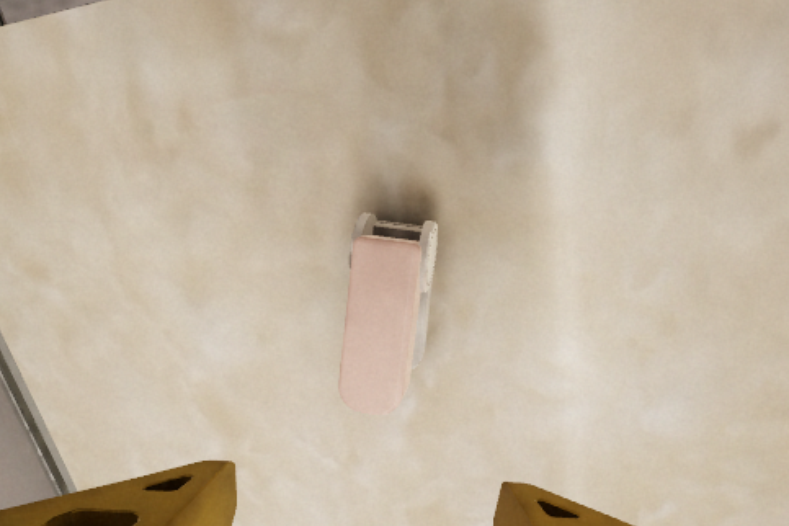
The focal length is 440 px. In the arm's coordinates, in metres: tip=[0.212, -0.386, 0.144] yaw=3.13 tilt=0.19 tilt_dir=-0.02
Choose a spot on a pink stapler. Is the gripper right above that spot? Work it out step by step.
Pink stapler: pixel (392, 347)
Where the gripper would land: (441, 301)
Gap right in the picture ~ -0.011 m
Gap up in the picture ~ -0.002 m
Picture right, in the arm's axes = (cos(yaw), sin(yaw)) = (cos(3.13), sin(3.13)) = (-1.000, 0.012)
Picture up, in the arm's axes = (-sin(yaw), cos(yaw)) = (-0.012, -1.000)
Move = gap right * picture right + gap up * picture up = -0.011 * (-1.000, 0.012) + (-0.002) * (-0.012, -1.000) = (0.011, 0.002) m
Target = tip + move = (0.212, -0.386) + (0.011, 0.002) = (0.223, -0.384) m
Distance to move = sqrt(0.011**2 + 0.002**2) = 0.011 m
Lined up (within 0.02 m)? 0.011 < 0.02, so yes
